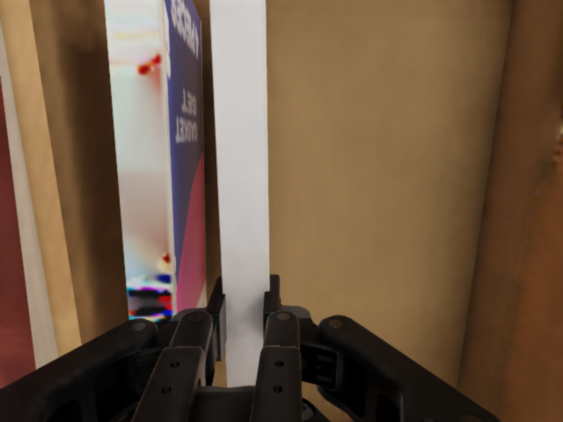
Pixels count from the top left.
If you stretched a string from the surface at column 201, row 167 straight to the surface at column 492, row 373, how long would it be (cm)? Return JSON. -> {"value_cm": 26.6}
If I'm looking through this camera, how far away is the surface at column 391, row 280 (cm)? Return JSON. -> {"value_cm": 26.1}
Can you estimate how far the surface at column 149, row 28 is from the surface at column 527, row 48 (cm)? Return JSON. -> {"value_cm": 23.1}
